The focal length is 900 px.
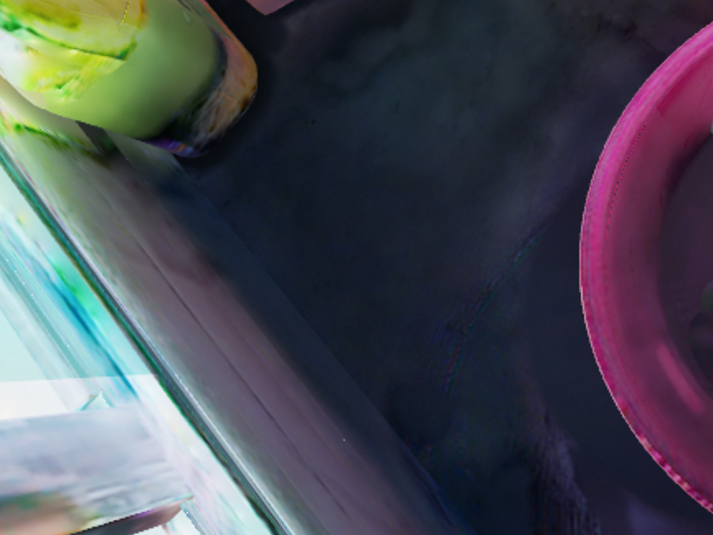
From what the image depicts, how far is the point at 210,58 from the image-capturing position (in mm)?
651

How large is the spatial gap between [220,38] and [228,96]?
4.5 centimetres

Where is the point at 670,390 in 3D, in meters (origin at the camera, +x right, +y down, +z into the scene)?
(0.196, 0.077, 0.548)

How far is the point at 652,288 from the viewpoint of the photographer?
23.31 inches

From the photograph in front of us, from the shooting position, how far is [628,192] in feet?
1.782

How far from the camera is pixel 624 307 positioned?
0.543 meters

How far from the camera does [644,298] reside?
57.5cm

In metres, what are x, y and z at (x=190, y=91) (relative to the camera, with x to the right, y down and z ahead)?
(-0.117, -0.126, 0.657)

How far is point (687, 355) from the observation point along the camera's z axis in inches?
23.60

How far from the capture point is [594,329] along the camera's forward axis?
0.526 metres

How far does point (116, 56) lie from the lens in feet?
1.862
